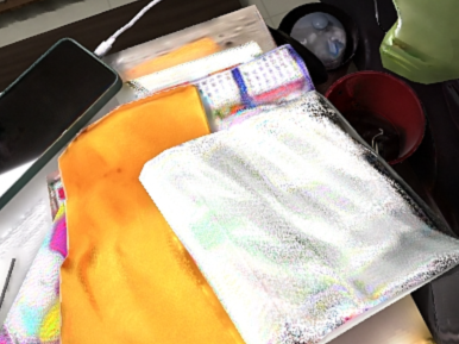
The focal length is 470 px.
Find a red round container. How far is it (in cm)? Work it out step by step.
Location: (400, 106)
Edge pixels: (349, 73), (418, 145)
Apparent span = √((418 - 349)² + (145 - 73)²) = 100 px
Actual span ≈ 30.1 cm
Distance = focal length · actual span / apparent span = 470 · 30.1 / 100 = 141.5 cm
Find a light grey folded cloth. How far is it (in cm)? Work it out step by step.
Location: (288, 201)
Edge pixels: (245, 120), (371, 315)
Apparent span = √((371 - 245)² + (315 - 120)²) = 232 px
Actual span ≈ 16.6 cm
Distance = focal length · actual span / apparent span = 470 · 16.6 / 232 = 33.6 cm
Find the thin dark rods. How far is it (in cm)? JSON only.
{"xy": [2, 295], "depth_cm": 35.5}
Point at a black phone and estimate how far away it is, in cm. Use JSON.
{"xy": [8, 150], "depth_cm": 38.7}
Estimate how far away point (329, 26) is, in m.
1.563
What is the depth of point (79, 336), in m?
0.332
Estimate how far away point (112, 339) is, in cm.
32.6
